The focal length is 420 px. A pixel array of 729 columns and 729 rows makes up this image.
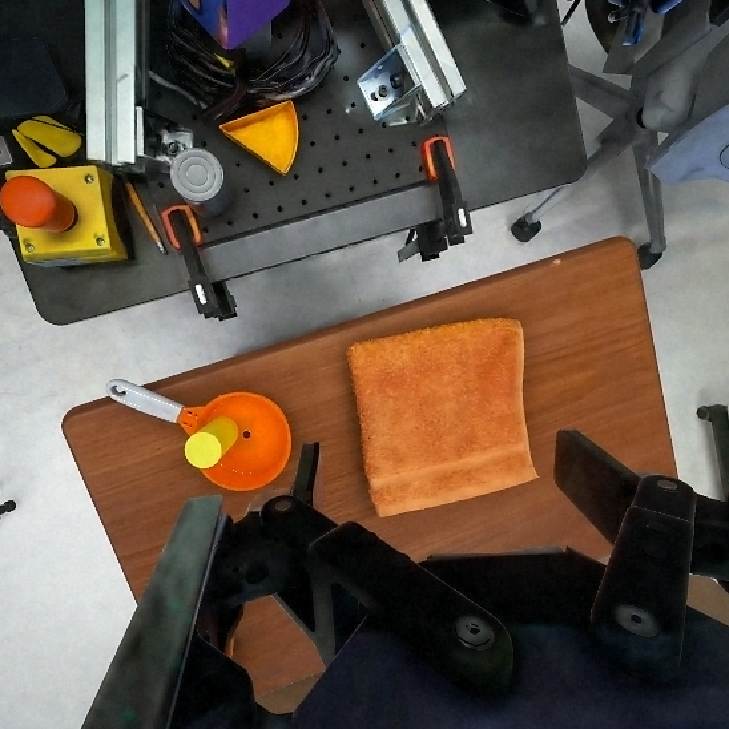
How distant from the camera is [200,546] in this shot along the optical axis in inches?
3.53

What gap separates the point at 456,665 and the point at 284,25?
502 millimetres

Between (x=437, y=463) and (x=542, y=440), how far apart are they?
130 millimetres

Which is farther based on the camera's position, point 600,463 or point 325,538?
point 600,463

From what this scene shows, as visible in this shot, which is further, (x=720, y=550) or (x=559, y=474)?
(x=559, y=474)

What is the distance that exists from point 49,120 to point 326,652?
1.592ft

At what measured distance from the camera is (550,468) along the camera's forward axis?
469 millimetres

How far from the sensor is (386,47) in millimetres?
403

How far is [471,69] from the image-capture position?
0.44 meters

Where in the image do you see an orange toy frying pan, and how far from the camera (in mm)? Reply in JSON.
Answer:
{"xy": [266, 450], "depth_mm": 398}

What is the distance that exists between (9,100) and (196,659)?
50.5 centimetres

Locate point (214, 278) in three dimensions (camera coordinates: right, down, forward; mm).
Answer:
(-154, -88, 419)

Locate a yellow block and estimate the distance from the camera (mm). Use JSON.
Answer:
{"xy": [204, 440], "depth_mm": 333}

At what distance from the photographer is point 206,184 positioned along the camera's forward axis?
1.117ft

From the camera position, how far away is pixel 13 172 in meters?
0.33

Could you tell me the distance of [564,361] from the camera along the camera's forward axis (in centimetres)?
45.4

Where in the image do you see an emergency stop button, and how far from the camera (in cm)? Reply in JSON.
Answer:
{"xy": [33, 201], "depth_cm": 29.4}

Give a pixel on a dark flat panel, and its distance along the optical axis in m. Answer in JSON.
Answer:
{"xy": [29, 81], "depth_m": 0.362}

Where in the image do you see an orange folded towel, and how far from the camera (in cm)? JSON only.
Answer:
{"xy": [440, 418], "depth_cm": 40.6}

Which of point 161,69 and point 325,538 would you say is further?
point 161,69

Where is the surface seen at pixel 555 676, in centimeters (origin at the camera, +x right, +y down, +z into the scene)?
(2.9, 4.8, 6.7)

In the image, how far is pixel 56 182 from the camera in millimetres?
335
